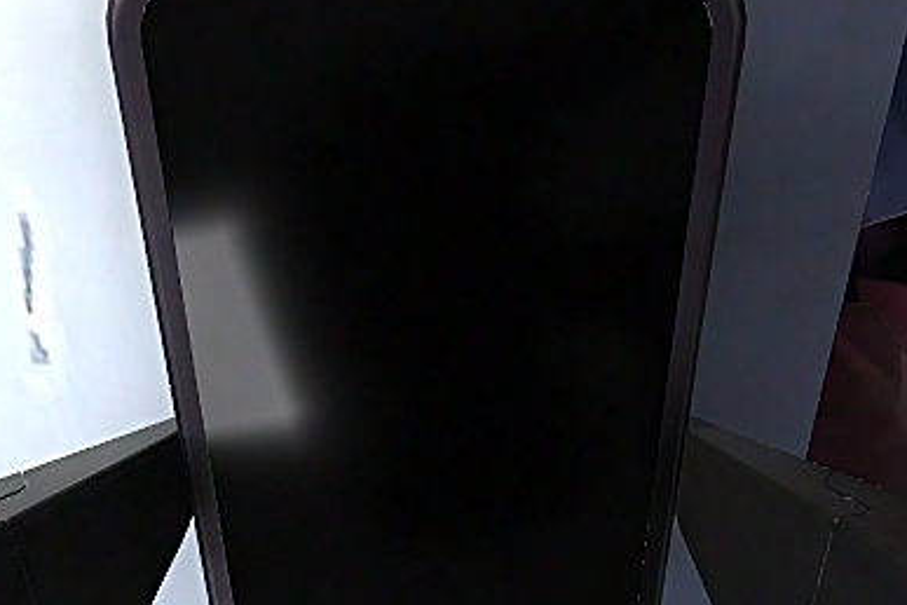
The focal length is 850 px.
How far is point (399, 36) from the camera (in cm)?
10.5
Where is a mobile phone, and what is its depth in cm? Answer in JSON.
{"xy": [390, 533], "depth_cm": 14.1}
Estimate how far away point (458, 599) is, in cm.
14.8
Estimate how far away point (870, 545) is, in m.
0.086
